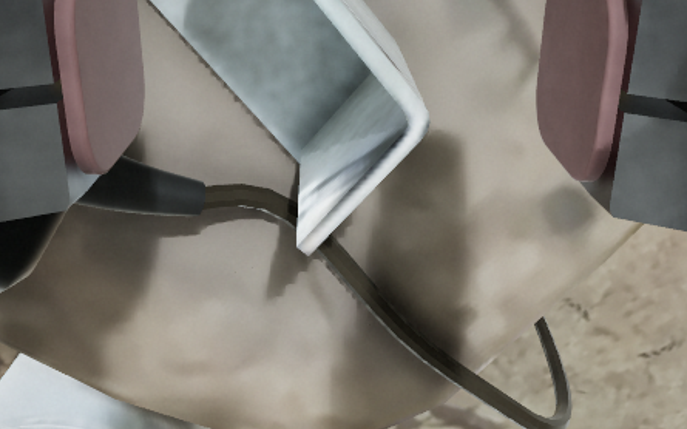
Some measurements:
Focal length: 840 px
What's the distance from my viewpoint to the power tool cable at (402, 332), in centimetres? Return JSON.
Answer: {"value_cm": 26.6}
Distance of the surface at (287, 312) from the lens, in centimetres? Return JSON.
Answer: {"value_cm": 27.0}
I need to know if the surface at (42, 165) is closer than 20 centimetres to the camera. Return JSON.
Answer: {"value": true}
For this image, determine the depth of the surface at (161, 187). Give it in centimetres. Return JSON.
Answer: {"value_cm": 22.3}
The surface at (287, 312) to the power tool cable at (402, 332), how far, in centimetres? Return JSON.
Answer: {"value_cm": 3.7}
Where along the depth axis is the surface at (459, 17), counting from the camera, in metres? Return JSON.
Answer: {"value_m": 0.236}
